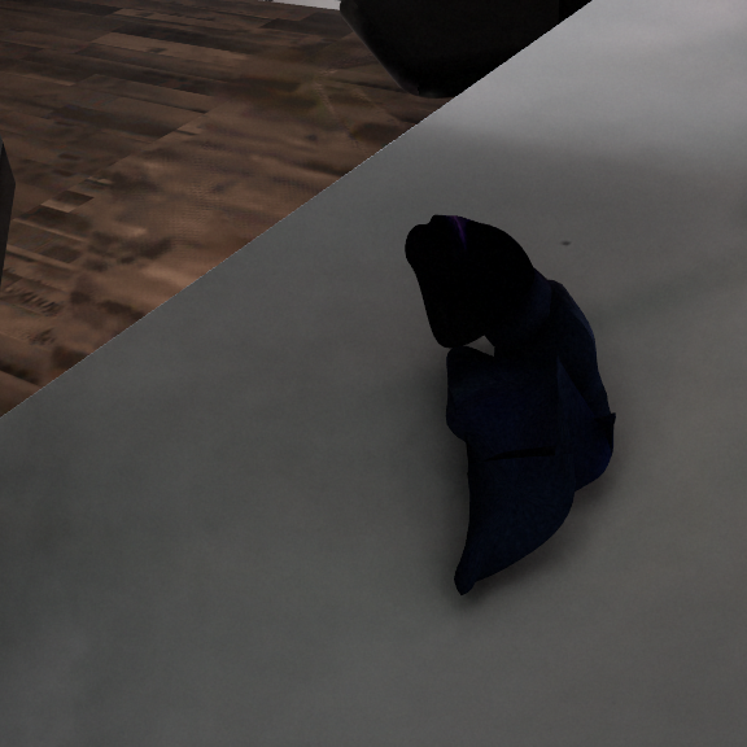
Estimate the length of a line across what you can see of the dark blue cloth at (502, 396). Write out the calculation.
Actual span ~ 6.6 cm
Opposite edges: (446, 405), (601, 382)
Span in pixels = sqrt((601 - 446)**2 + (405 - 382)**2) = 157 px
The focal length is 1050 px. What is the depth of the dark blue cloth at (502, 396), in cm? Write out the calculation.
Depth = focal length * actual span / span in pixels = 1050 * 6.6 / 157 = 44.1 cm
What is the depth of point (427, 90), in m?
1.815
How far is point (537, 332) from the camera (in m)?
0.479
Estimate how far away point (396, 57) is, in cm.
188.4
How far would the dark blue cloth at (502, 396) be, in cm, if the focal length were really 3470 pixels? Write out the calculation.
Depth = focal length * actual span / span in pixels = 3470 * 6.6 / 157 = 145.9 cm
